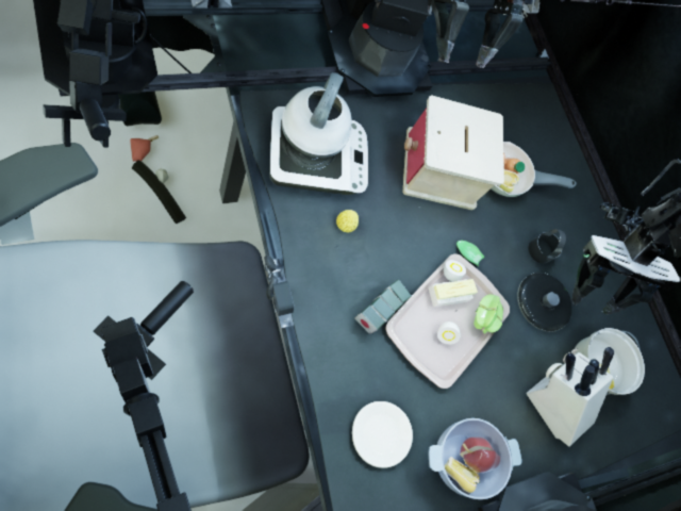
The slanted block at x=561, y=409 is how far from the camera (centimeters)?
94.1 cm
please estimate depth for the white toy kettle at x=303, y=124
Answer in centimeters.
96.7 cm
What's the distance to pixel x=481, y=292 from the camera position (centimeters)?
105.2 cm
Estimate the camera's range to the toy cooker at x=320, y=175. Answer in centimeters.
100.5 cm
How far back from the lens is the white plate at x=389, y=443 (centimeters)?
90.5 cm
